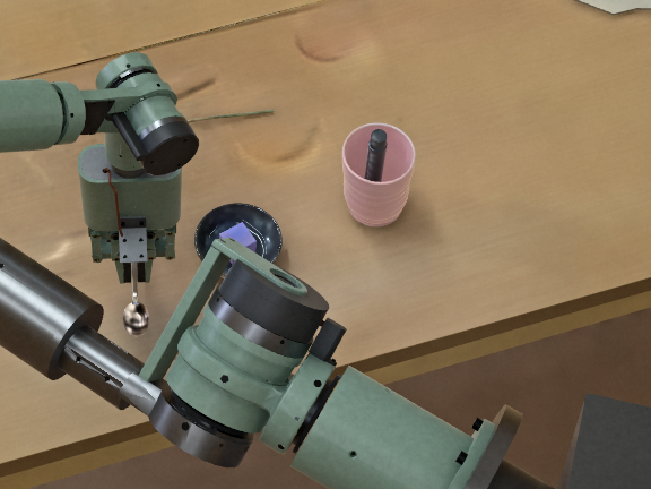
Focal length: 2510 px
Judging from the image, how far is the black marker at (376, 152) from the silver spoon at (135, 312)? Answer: Approx. 30 cm.
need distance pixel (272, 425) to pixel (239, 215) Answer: Approx. 73 cm.
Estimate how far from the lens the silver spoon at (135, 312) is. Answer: Approx. 257 cm.
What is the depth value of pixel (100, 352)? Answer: Approx. 203 cm.
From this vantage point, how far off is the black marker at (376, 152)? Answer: Approx. 261 cm.
